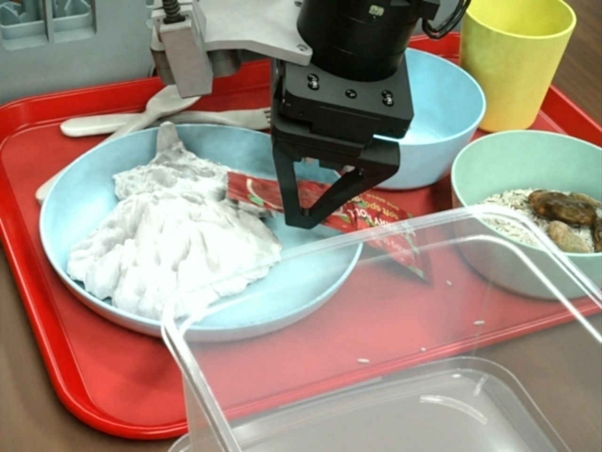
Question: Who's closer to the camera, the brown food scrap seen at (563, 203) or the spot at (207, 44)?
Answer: the spot at (207, 44)

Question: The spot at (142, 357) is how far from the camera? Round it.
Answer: approximately 21 inches

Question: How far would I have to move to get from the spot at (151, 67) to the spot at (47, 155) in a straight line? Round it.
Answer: approximately 4 inches

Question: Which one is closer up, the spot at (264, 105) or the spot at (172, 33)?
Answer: the spot at (172, 33)

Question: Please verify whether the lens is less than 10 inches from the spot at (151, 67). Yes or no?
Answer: no

